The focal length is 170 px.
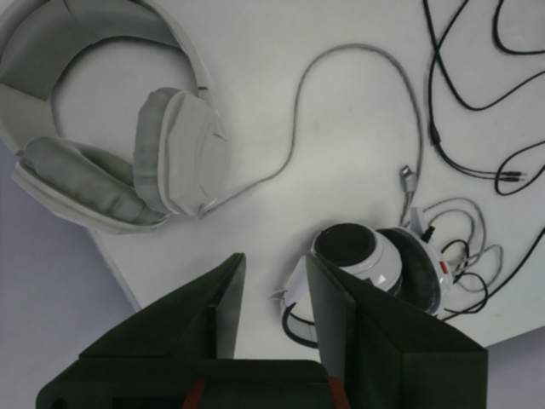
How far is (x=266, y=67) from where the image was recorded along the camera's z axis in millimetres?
192

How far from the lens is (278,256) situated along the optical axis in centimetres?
24.6

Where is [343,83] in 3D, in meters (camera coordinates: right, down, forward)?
(0.086, -0.147, 0.205)

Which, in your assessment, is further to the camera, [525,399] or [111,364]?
[525,399]

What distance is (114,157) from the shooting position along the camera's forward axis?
0.178 meters

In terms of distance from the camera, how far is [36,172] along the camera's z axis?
12.1 centimetres

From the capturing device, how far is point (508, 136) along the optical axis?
0.804 feet

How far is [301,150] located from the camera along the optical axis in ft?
0.710

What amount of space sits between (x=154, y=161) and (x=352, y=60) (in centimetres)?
24.1

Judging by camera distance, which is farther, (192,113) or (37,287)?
(37,287)

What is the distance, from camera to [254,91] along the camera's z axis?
196 millimetres

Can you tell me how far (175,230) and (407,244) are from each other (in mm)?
272

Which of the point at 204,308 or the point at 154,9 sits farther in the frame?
the point at 154,9

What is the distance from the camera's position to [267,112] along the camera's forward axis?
203 mm

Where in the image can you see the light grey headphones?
(106, 180)

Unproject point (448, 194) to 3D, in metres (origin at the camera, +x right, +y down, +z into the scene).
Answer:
(0.264, -0.015, 0.255)

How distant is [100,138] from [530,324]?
790mm

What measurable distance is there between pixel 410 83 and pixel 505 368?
54.1cm
